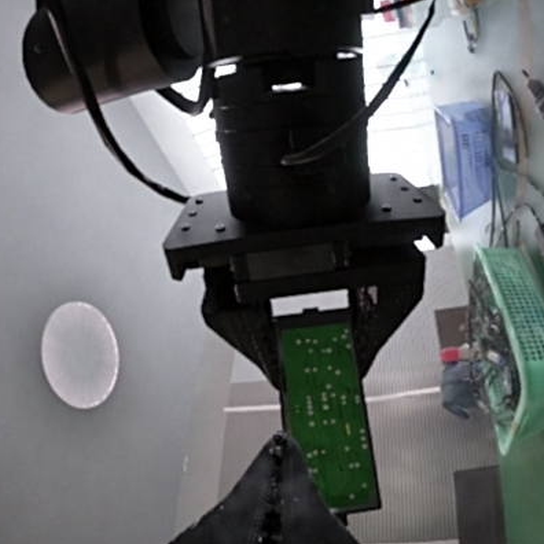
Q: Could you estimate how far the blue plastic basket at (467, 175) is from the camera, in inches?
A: Depth: 32.0 in.
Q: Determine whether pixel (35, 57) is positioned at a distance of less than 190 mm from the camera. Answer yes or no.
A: Yes
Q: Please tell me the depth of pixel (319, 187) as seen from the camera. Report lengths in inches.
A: 4.9 in, roughly.
